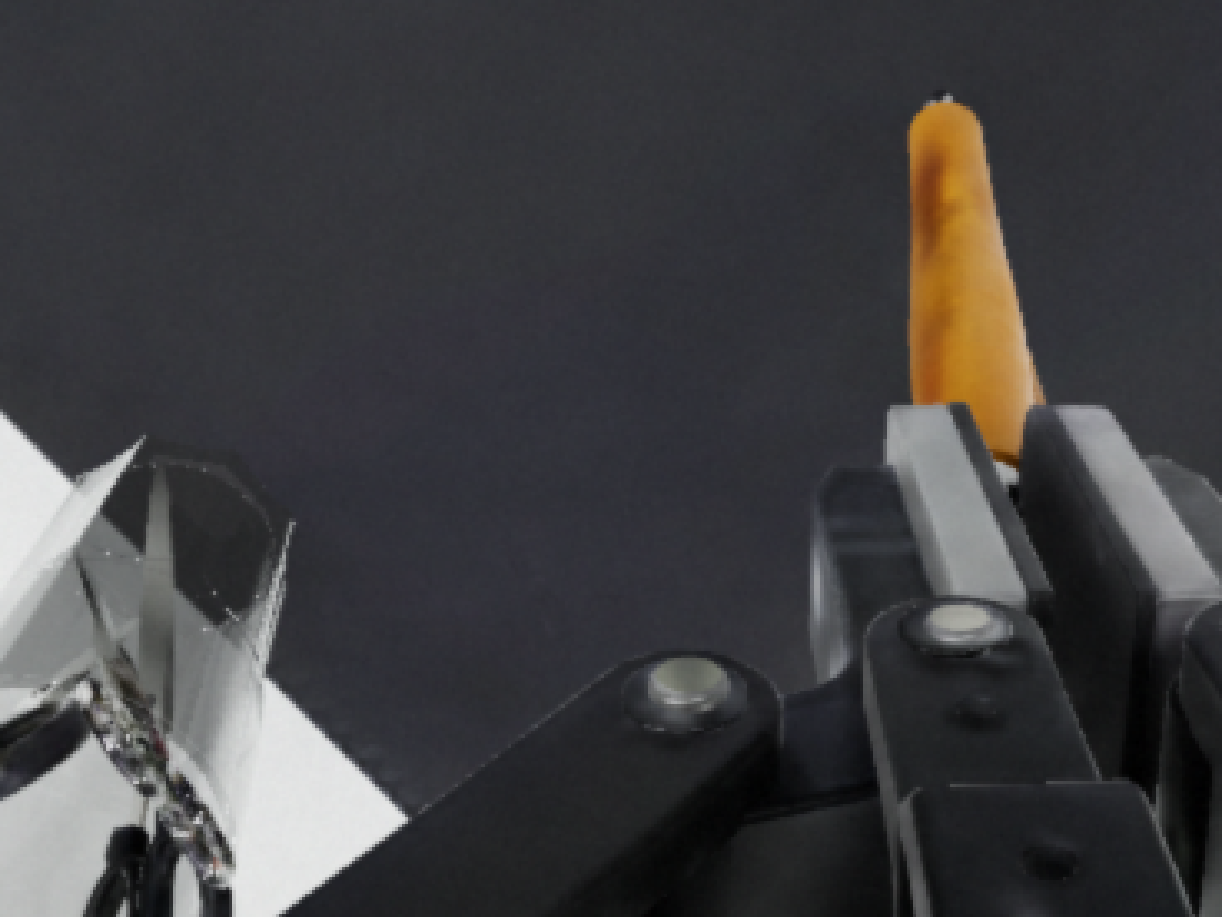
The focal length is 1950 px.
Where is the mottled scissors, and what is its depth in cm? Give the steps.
Location: (207, 835)
Edge pixels: (88, 677), (227, 886)
Size in the image = sqrt((227 - 88)^2 + (886 - 677)^2) = 251 px
True size: about 5.0 cm
Depth = focal length * true size / size in the image = 1950 * 5.0 / 251 = 38.8 cm
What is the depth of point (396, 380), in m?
0.496
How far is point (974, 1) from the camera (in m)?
0.454
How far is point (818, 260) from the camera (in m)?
0.482
